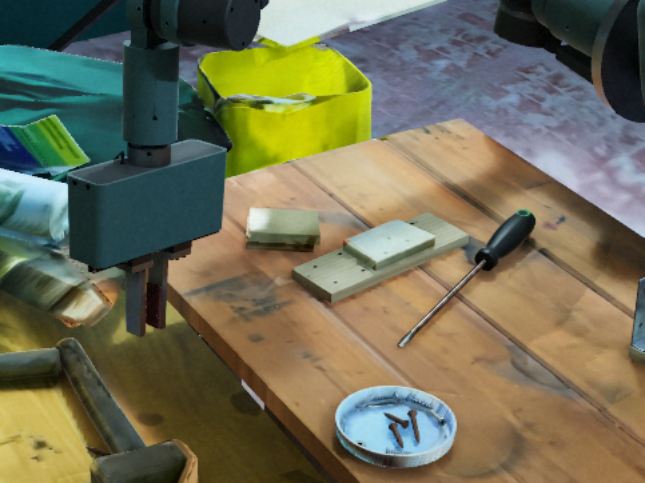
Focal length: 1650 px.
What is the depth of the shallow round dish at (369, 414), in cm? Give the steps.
Physical size: about 9.8 cm
Edge pixels: (336, 426), (456, 426)
Apparent size = 456 - 336 = 120 px
Depth = focal length * physical size / apparent size = 1650 * 9.8 / 120 = 134.8 cm
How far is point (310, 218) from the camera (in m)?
1.632
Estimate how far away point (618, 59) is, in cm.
159.4
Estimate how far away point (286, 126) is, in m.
1.940
